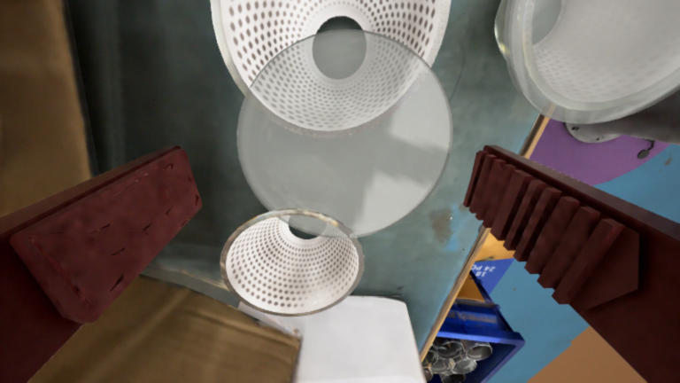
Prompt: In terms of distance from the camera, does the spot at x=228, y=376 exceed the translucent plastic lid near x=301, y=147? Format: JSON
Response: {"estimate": true}

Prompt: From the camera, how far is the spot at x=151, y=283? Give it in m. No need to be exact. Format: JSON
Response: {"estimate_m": 0.16}

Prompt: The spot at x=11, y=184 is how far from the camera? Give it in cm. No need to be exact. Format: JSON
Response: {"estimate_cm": 14}

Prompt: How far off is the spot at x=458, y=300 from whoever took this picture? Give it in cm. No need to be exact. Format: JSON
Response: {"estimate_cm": 66}

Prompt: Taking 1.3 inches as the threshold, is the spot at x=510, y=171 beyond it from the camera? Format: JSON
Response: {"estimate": true}

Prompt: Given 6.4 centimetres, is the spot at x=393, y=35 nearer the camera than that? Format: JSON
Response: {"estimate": false}

